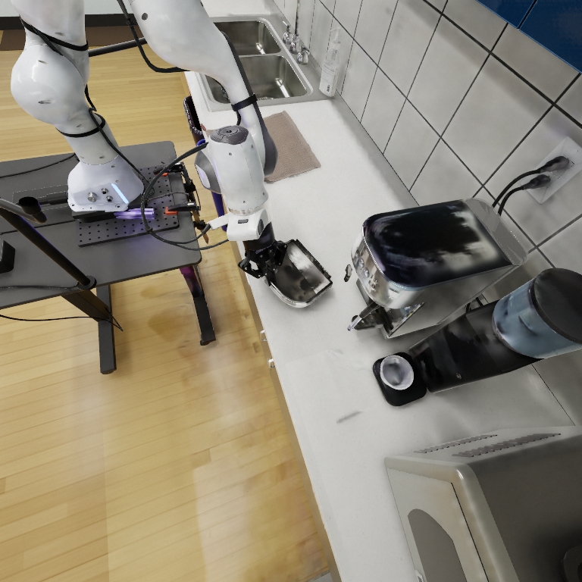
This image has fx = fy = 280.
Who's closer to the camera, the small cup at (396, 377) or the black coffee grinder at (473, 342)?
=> The black coffee grinder.
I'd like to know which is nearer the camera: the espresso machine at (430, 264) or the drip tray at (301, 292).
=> The espresso machine.
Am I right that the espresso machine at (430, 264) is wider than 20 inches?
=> No.
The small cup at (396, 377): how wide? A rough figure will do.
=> Approximately 3 inches.
